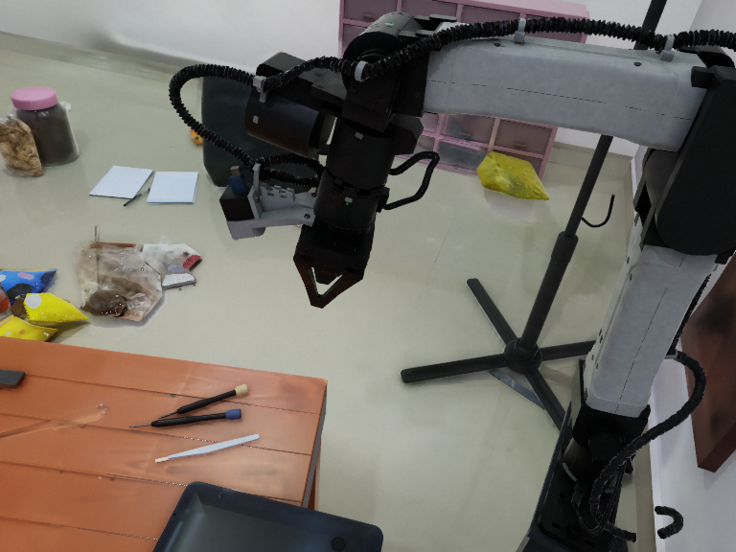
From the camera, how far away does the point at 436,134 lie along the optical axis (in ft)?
6.986

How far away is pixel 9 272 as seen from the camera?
146.0 centimetres

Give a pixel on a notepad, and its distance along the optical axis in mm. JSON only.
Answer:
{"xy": [165, 192], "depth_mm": 1882}

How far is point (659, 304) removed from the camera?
0.437m

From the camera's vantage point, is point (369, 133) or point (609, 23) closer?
point (609, 23)

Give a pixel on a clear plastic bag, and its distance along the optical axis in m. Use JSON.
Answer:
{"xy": [121, 259], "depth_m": 1.538}

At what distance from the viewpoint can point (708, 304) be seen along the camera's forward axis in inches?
38.19

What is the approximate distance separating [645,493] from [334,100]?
1047mm

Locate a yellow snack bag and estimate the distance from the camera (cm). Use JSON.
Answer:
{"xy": [62, 312], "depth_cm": 131.5}

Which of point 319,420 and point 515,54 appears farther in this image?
point 319,420

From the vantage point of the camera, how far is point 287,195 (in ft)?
1.603

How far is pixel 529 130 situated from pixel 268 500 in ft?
5.937

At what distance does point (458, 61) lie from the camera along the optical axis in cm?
36.5

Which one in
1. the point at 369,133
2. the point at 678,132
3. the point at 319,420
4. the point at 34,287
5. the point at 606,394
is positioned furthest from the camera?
the point at 34,287

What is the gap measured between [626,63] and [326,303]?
334 millimetres

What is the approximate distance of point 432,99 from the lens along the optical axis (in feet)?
1.259

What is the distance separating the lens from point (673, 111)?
0.345 meters

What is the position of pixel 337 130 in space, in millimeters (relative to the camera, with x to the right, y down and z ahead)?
(-25, -119, 432)

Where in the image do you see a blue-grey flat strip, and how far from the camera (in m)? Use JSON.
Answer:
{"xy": [499, 376], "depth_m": 1.332}

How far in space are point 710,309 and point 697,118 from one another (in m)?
0.745

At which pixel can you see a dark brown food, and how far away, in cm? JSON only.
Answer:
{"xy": [102, 306], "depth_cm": 135.6}

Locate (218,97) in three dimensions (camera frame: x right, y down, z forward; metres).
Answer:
(-0.497, -0.596, 1.758)
